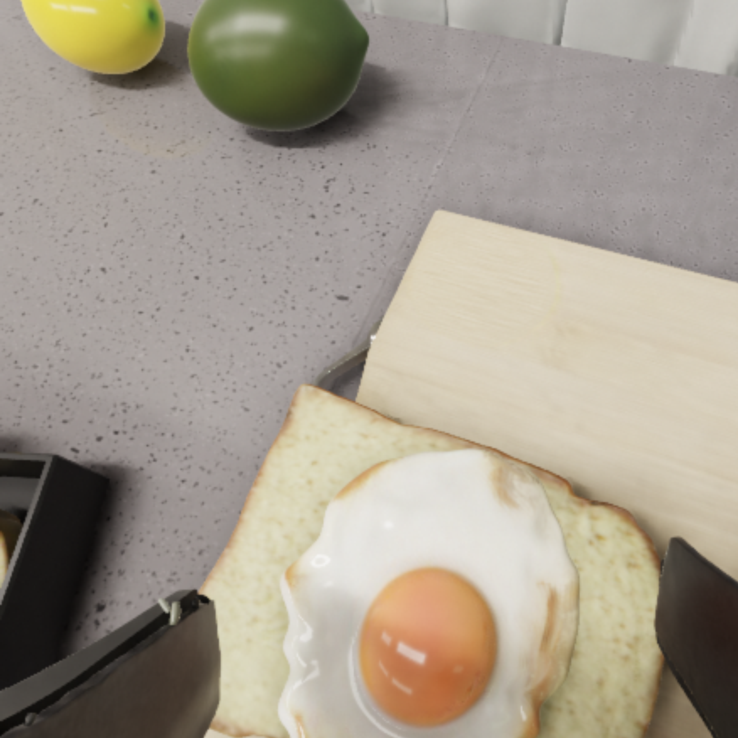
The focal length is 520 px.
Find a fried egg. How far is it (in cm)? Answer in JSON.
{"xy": [447, 678], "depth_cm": 13.4}
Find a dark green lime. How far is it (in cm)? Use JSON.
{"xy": [310, 73], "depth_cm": 23.8}
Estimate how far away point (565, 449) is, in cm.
18.8
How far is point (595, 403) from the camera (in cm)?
19.4
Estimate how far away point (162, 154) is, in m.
0.283
